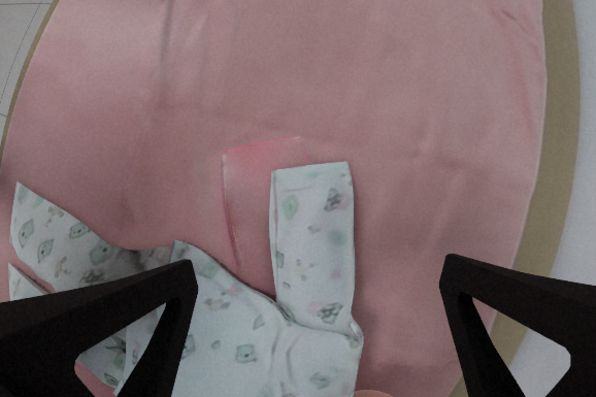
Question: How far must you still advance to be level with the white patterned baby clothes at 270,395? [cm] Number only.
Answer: 3.7

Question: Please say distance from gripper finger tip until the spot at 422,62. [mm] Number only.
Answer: 261

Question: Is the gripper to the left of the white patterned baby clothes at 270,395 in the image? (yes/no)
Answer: No

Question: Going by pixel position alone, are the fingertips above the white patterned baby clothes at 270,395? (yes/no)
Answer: Yes

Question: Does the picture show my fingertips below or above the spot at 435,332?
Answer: Above

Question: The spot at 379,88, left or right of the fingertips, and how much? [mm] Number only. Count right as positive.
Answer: 61

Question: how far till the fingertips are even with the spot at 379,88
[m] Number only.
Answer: 0.198

